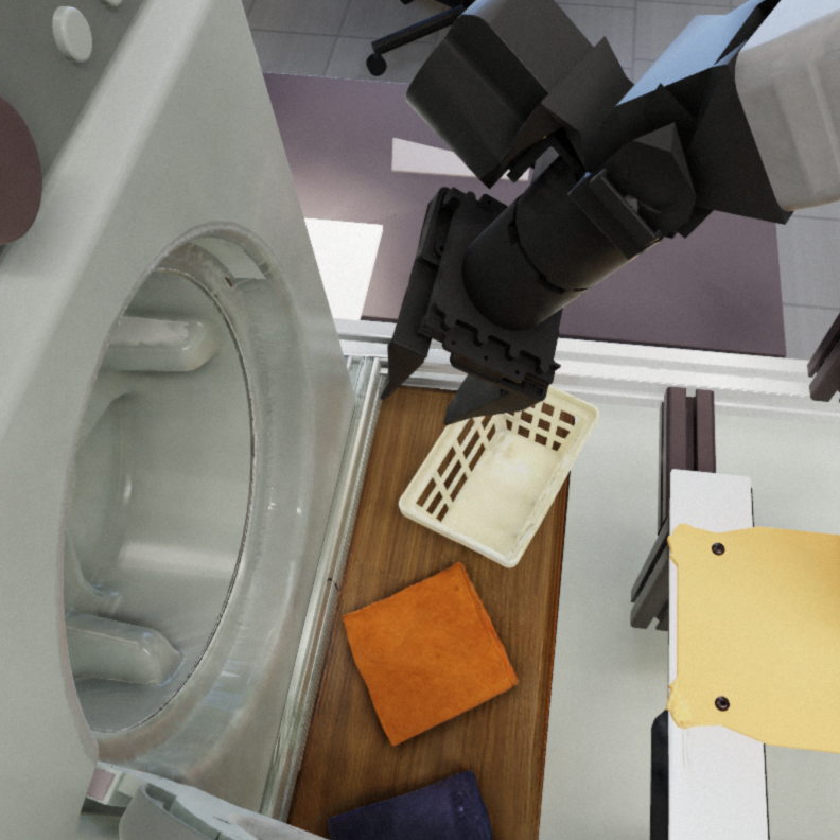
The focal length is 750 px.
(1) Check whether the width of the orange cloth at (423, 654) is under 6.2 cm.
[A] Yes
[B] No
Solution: B
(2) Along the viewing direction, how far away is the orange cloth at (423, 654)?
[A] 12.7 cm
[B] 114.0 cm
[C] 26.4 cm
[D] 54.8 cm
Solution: D
